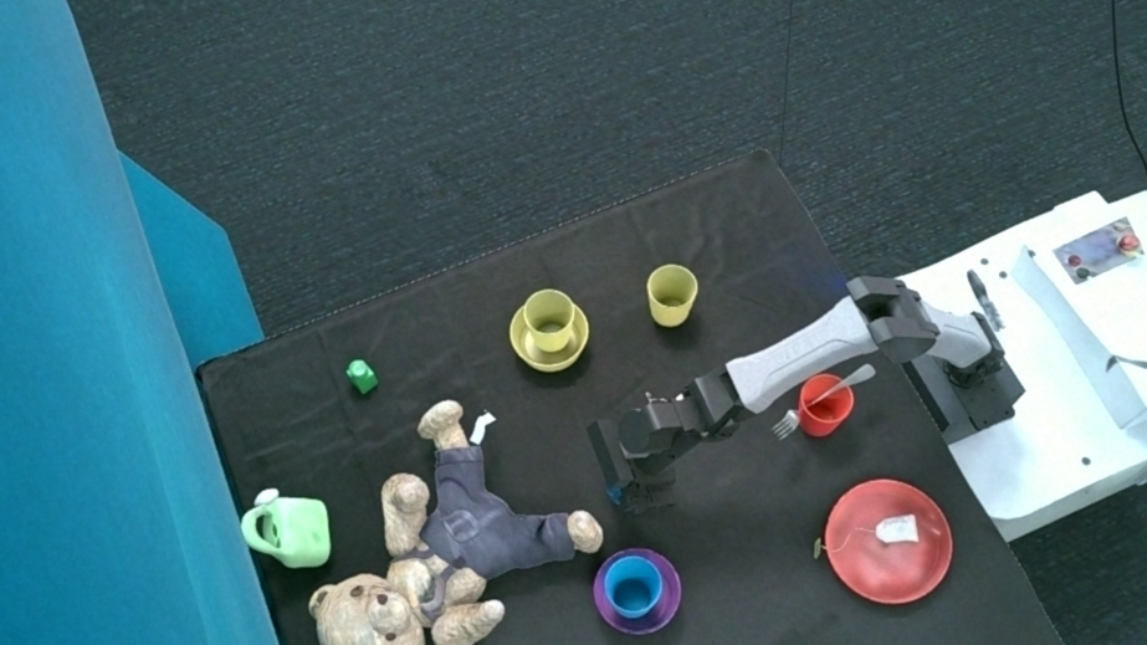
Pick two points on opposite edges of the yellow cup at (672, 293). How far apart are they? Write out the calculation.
Actual span ≈ 9.6 cm
Edge pixels: (672, 264), (672, 325)
Span in the image = 325 - 264 = 61 px
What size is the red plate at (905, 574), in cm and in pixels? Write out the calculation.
Actual span ≈ 17.9 cm
Edge pixels: (842, 496), (933, 587)
Span in the image = √((933 - 842)² + (587 - 496)²) = 129 px
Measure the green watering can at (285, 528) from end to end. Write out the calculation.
Actual span ≈ 12.5 cm
Edge pixels: (242, 518), (329, 539)
Span in the image = √((329 - 242)² + (539 - 518)²) = 89 px
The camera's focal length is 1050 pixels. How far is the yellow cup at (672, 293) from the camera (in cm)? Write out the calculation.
Depth = focal length × actual span / span in the image = 1050 × 9.6 / 61 = 165.2 cm
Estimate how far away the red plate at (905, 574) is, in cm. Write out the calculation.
Depth = focal length × actual span / span in the image = 1050 × 17.9 / 129 = 145.7 cm
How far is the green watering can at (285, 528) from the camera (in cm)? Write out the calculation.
Depth = focal length × actual span / span in the image = 1050 × 12.5 / 89 = 147.5 cm
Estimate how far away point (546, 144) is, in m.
2.49
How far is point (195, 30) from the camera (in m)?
2.61
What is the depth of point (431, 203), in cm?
241.8
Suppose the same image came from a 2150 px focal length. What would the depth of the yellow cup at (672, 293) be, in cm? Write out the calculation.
Depth = focal length × actual span / span in the image = 2150 × 9.6 / 61 = 338.4 cm
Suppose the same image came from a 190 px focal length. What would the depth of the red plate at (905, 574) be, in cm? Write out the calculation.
Depth = focal length × actual span / span in the image = 190 × 17.9 / 129 = 26.4 cm
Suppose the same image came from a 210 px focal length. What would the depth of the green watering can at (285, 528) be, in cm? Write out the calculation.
Depth = focal length × actual span / span in the image = 210 × 12.5 / 89 = 29.5 cm
